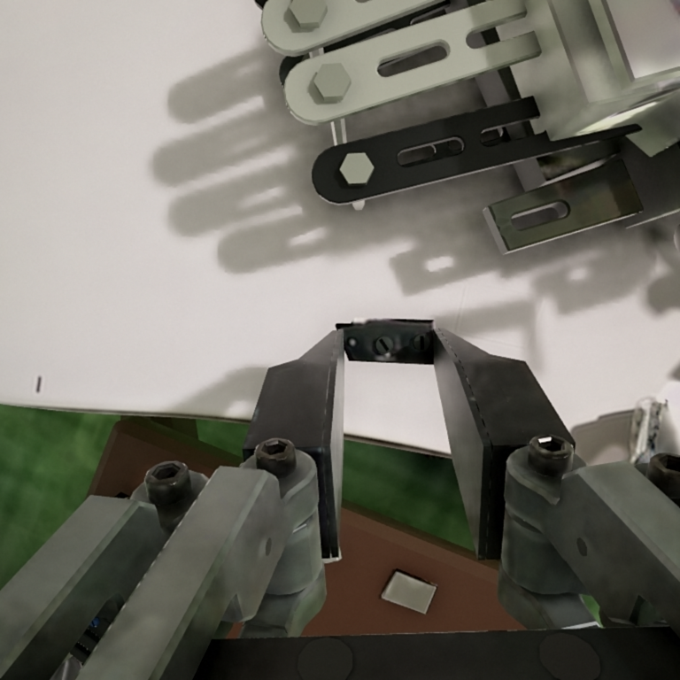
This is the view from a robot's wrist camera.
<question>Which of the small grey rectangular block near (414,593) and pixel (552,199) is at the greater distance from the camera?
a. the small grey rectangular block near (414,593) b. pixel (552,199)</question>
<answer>a</answer>
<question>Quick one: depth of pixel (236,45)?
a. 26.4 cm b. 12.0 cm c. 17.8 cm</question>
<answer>c</answer>
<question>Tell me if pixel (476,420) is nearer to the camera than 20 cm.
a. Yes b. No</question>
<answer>a</answer>
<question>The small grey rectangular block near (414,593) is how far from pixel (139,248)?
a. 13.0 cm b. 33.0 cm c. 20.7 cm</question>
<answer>c</answer>
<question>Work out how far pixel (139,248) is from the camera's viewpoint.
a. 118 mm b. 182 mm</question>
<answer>b</answer>
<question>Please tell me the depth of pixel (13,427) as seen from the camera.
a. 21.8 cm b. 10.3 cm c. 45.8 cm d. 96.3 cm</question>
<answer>c</answer>
